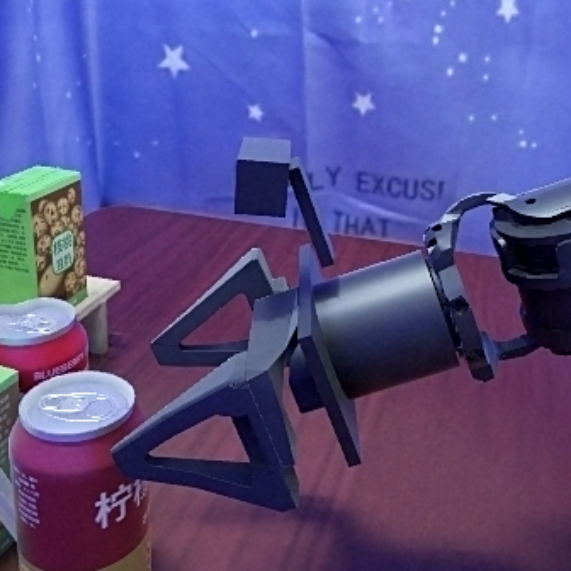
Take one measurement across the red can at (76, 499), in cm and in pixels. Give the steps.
Physical size ~ 6.4 cm
Edges: (13, 503), (149, 496)
Apparent size = sqrt((149 - 13)**2 + (503 - 496)**2) = 136 px
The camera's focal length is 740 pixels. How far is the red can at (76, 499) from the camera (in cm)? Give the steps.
Depth = focal length * physical size / apparent size = 740 * 6.4 / 136 = 34.8 cm
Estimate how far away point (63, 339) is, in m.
0.432
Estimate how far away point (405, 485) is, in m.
0.484
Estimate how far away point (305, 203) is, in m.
0.324
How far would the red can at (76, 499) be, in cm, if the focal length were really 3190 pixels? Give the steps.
Depth = focal length * physical size / apparent size = 3190 * 6.4 / 136 = 150.1 cm
